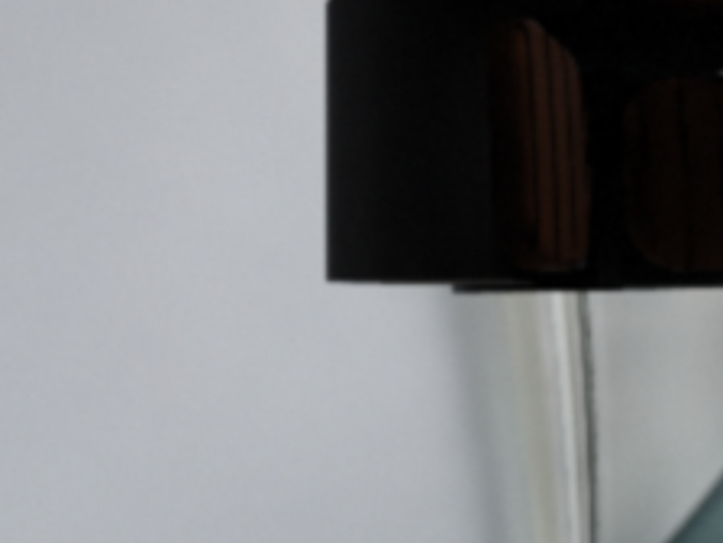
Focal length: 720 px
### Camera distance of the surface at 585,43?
6.6 cm.

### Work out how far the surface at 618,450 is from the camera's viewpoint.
87.9 cm.

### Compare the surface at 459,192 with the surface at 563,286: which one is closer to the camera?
The surface at 459,192.

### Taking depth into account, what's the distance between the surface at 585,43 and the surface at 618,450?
90.7 cm.

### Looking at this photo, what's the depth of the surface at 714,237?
5.9 cm.

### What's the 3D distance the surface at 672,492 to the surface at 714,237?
115.5 cm.

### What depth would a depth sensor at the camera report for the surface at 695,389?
99.1 cm.

